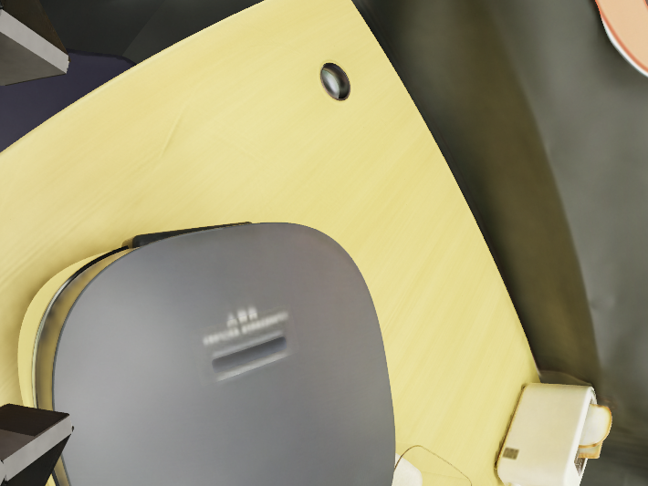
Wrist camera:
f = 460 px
What's the depth to the rice cooker near <235, 475> (inches)? Answer: approx. 9.1 inches
In this photo, does point <149, 45> lie less than 20 inches from the point the shot was taken from? (yes/no) Answer: no
Is it the case that the white toaster near <546, 431> lies farther from the camera than point <375, 177>? (yes/no) Answer: yes
How far from the camera would you say point <159, 468> is (inches)? Answer: approx. 8.0 inches
Distance of point <543, 427> from camera < 45 inches? (yes/no) Answer: yes
From this vantage point, how far off is point <125, 202> (inches)? Answer: approx. 16.0 inches
Depth to point <257, 104>, please. Report lengths in inches. Answer: approx. 20.6 inches
how far is it the rice cooker near <235, 475> to the white toaster near <546, 431>
Report lengths in inches. Answer: approx. 30.9 inches
